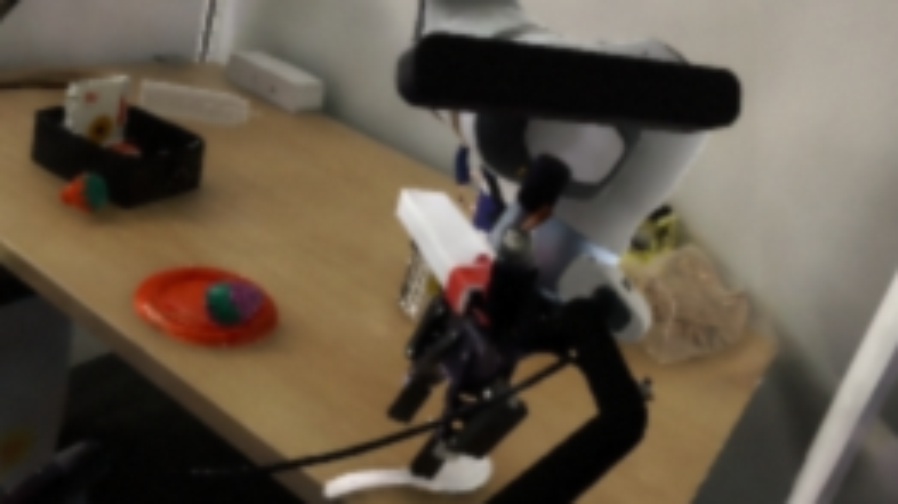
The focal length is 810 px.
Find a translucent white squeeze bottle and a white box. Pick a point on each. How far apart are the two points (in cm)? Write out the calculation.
Translucent white squeeze bottle: at (200, 104), depth ≈ 127.2 cm
White box: at (310, 94), depth ≈ 148.6 cm
Difference in the image plane ≈ 14.9 cm
Depth difference = 148.6 - 127.2 = 21.4 cm
Total distance = √(difference in the image plane² + depth difference²) = √(14.9² + 21.4²) = 26.1 cm
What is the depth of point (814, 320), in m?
1.152
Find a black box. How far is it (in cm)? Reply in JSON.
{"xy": [149, 180], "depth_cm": 97.1}
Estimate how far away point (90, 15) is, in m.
1.398
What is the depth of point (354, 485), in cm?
63.9
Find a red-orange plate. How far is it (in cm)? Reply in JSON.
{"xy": [186, 324], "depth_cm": 77.2}
